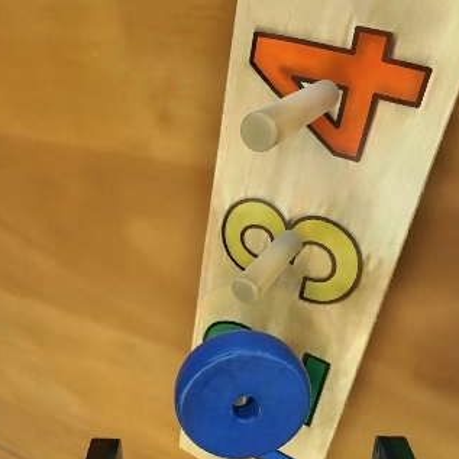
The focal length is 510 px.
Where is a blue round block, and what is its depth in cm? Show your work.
Position in the image: (280, 396)
Edges: (173, 394), (311, 394)
Span in pixels = 311 - 173 = 138 px
Actual span ~ 3.8 cm
Distance = focal length * actual span / span in pixels = 510 * 3.8 / 138 = 14.0 cm
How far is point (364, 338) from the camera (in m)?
0.14
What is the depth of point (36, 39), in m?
0.17
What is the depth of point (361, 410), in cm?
16.4
